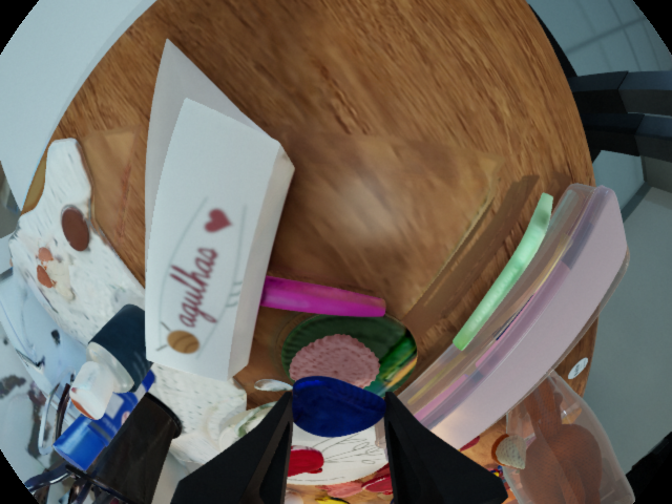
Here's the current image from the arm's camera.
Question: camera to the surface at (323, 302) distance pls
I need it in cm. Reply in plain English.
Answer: Roughly 12.3 cm from the viewpoint.

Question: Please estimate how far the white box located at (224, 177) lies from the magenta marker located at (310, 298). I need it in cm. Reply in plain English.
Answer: Somewhere around 6.6 cm.

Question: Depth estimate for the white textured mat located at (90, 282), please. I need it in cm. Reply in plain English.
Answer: 12.5 cm.

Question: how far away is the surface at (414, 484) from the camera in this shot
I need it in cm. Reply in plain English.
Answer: 8.1 cm from the camera.

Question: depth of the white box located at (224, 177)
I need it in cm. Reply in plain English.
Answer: Estimated at 8.3 cm.

